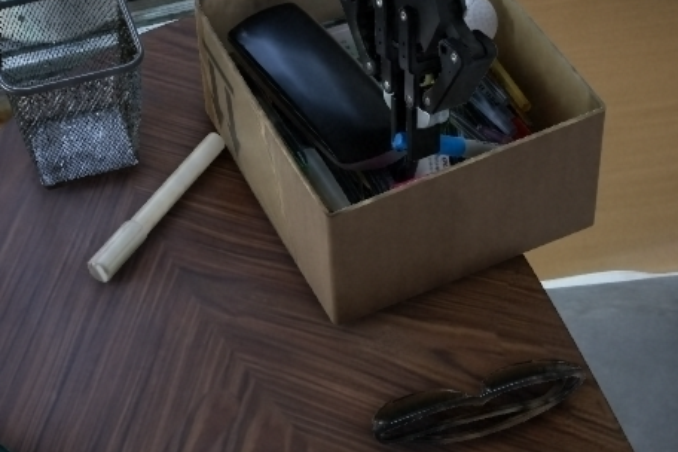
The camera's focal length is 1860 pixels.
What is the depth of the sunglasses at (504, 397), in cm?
116.4
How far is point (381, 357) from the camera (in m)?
1.189
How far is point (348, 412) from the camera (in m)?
1.159
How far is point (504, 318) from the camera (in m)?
1.211
